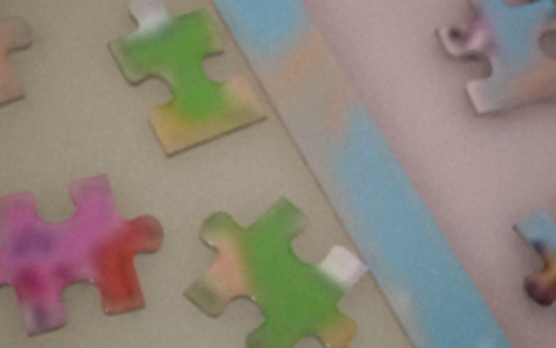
depth at the spot at [134, 166]:
25.4 centimetres
lens-to-spot at [74, 6] distance:
26.8 centimetres
the spot at [134, 166]–the spot at [321, 262] distance:
3.9 centimetres
distance between the spot at [212, 231] and the spot at [51, 32]:
5.2 centimetres
the spot at [321, 262] range from camera:
24.7 centimetres
